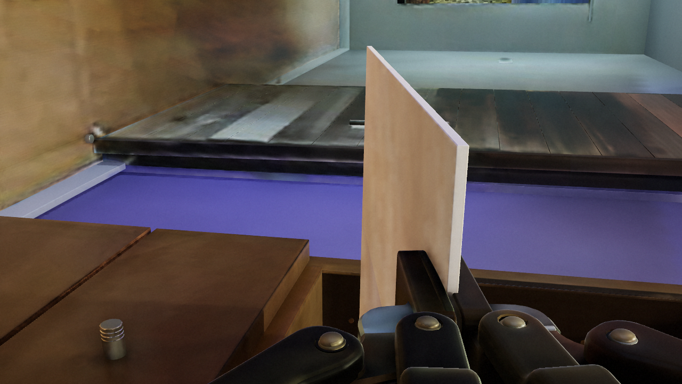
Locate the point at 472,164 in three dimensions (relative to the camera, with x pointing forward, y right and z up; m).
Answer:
(1.934, 0.378, 0.079)

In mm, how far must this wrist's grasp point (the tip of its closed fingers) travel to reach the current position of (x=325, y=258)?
332

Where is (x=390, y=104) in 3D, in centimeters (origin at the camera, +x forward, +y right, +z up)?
(23.9, 1.8, 3.1)

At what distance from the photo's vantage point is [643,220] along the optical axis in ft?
5.727

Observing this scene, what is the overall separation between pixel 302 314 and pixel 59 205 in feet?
5.376

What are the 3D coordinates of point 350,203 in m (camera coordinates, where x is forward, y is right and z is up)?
(1.885, 0.026, -0.032)

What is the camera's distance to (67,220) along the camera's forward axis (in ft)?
5.775

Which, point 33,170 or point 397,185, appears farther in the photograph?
point 33,170

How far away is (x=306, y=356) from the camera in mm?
112

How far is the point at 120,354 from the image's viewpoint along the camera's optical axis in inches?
13.17

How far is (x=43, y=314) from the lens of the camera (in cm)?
37.9

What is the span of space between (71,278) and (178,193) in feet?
5.186

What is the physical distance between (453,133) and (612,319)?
0.357 metres

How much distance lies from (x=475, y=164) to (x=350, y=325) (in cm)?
150.4

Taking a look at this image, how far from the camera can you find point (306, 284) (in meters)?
0.456

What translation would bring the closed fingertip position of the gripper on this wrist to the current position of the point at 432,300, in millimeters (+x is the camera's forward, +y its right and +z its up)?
(-31, -3, 2)

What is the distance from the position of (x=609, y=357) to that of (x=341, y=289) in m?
0.371

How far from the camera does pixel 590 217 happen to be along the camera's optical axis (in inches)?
69.54

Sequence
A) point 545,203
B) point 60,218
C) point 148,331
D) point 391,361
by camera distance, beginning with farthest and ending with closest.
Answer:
1. point 545,203
2. point 60,218
3. point 148,331
4. point 391,361

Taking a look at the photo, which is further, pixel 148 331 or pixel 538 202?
pixel 538 202

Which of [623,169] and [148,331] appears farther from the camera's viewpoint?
[623,169]

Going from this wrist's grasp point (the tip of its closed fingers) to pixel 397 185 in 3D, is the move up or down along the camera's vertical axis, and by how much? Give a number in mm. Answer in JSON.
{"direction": "up", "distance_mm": 26}

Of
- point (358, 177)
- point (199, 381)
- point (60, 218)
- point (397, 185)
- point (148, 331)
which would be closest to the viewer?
point (397, 185)

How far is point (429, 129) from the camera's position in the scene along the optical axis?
16.1 centimetres

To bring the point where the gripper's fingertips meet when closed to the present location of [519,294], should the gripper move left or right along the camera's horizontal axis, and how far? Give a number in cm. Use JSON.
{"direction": "right", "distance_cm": 9.9}

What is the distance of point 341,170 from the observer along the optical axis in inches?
81.61

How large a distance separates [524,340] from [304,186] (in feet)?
6.326
